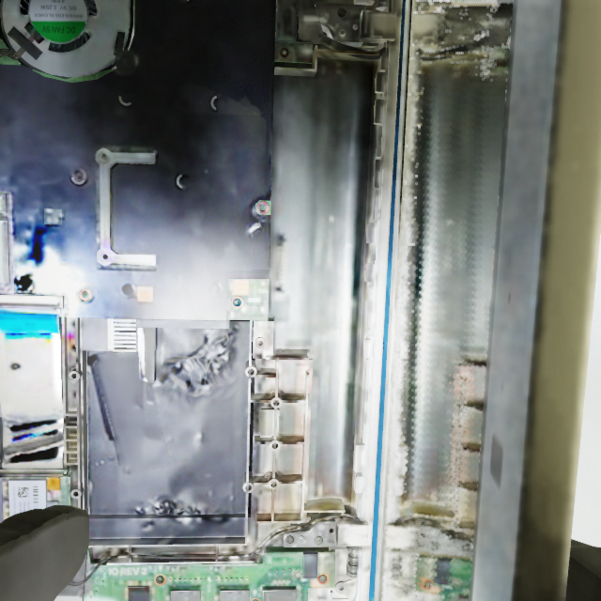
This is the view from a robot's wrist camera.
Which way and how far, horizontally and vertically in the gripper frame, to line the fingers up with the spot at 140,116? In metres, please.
left: 0.07m and up: 0.10m
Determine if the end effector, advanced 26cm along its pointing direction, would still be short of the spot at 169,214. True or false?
false
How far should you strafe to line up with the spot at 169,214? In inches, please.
left: 2in
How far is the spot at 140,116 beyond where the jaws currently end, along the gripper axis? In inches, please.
6in
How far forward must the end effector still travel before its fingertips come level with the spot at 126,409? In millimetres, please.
174mm
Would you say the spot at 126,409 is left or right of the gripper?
left
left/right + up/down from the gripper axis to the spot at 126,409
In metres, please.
left: 0.08m and down: 0.03m
